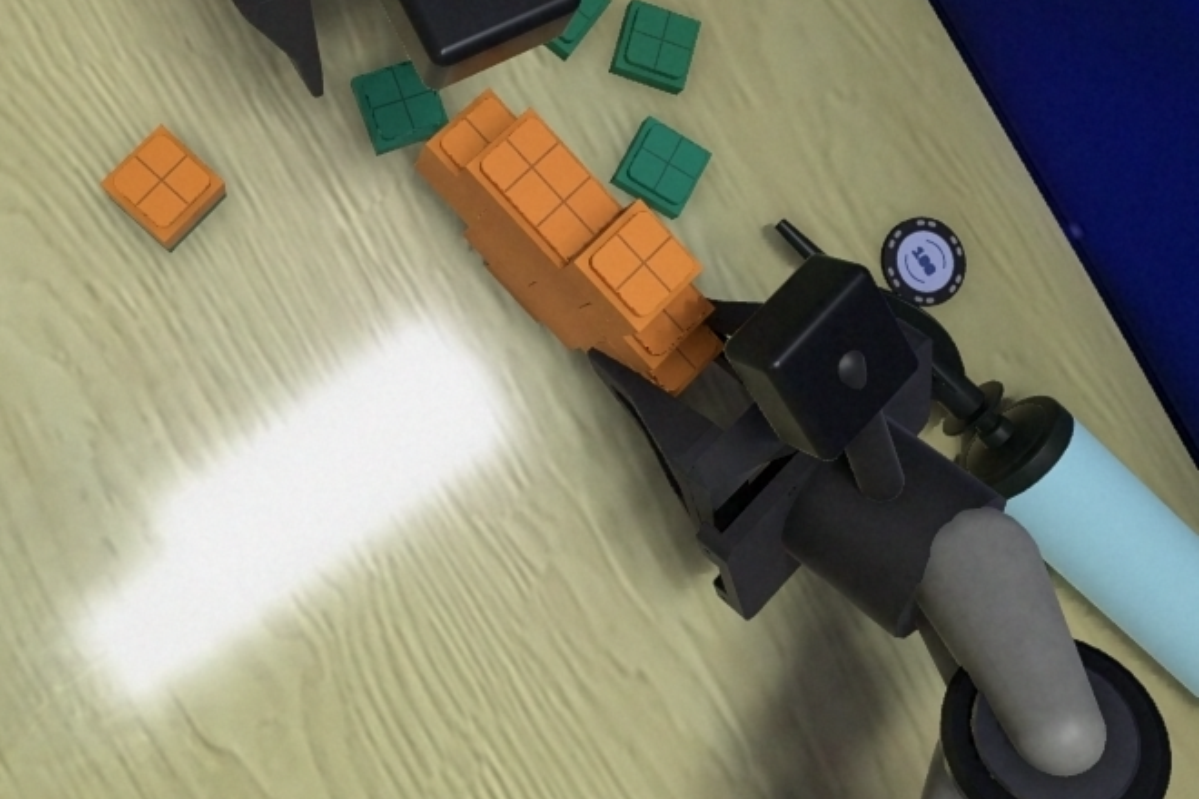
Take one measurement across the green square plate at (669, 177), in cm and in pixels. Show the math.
Physical size: about 3.2 cm
Edges: (628, 149), (694, 186)
Size in pixels = sqrt((694 - 628)^2 + (186 - 149)^2) = 76 px
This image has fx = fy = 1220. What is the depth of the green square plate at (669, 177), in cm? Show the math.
Distance = focal length * physical size / size in pixels = 1220 * 3.2 / 76 = 51.4 cm
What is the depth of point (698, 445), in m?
0.395
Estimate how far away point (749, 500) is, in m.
0.429
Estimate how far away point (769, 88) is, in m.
0.534
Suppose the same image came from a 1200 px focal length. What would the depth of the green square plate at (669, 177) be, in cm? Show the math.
Distance = focal length * physical size / size in pixels = 1200 * 3.2 / 76 = 50.5 cm
